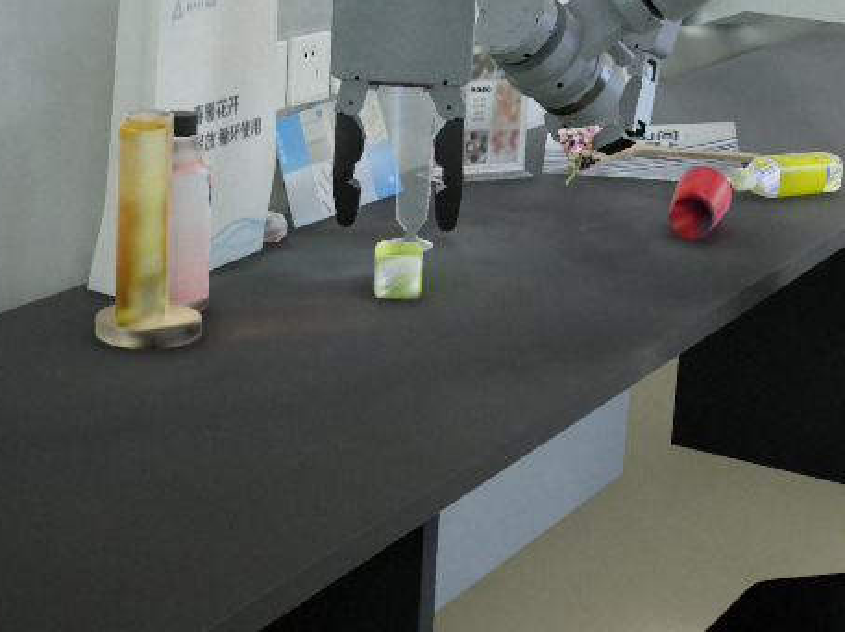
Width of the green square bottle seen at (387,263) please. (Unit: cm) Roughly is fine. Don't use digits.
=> Five centimetres.
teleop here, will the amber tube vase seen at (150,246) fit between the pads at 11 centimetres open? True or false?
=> True.
